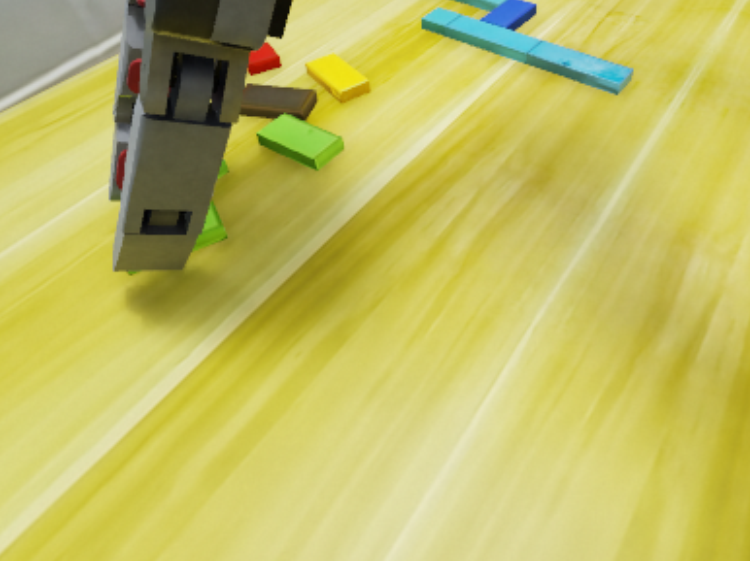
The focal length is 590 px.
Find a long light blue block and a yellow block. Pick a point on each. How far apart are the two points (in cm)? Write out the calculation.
Long light blue block: pixel (539, 55), depth ~ 51.2 cm
Yellow block: pixel (342, 78), depth ~ 48.7 cm
Offset in the image plane ~ 16.7 cm
Depth offset = 51.2 - 48.7 = 2.5 cm
Straight-line distance = sqrt(offset in the image plane**2 + depth offset**2) = sqrt(16.7**2 + 2.5**2) = 16.9 cm
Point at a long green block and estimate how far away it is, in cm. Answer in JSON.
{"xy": [307, 146], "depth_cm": 42.2}
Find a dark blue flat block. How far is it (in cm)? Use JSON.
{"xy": [515, 18], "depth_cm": 56.2}
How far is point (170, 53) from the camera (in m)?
0.235
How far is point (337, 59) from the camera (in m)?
0.510
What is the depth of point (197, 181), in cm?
28.1
